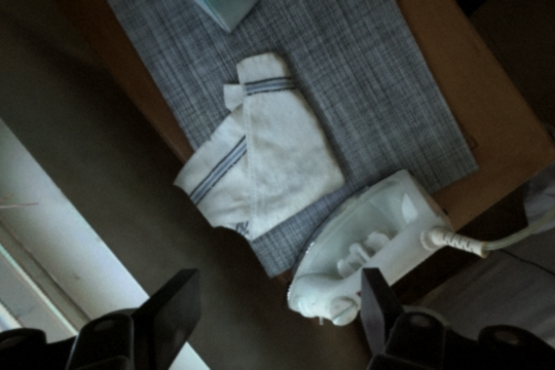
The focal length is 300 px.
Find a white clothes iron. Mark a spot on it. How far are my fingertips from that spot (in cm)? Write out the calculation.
Where the fingertips would meet: pixel (282, 284), depth ≈ 12.7 cm
White clothes iron: pixel (385, 241), depth ≈ 35.3 cm
Forward = object depth − fingertip depth = 35.3 − 12.7 = 22.6 cm
Right of the fingertips ≈ 10.3 cm
Down from the fingertips ≈ 2.4 cm
Total distance = √(forward² + right² + down²) = √(22.6² + 10.3² + 2.4²) = 25.0 cm
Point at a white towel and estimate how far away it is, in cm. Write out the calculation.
Location: (252, 178)
Edge pixels: (182, 189), (312, 111)
Apparent span = √((312 − 182)² + (189 − 111)²) = 152 px
True span ≈ 21.1 cm
Depth = focal length × true span / apparent span = 300 × 21.1 / 152 = 41.6 cm
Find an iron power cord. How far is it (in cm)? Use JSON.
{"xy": [494, 246], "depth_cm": 24.6}
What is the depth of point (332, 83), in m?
0.397
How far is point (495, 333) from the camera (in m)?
0.070
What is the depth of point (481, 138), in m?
0.399
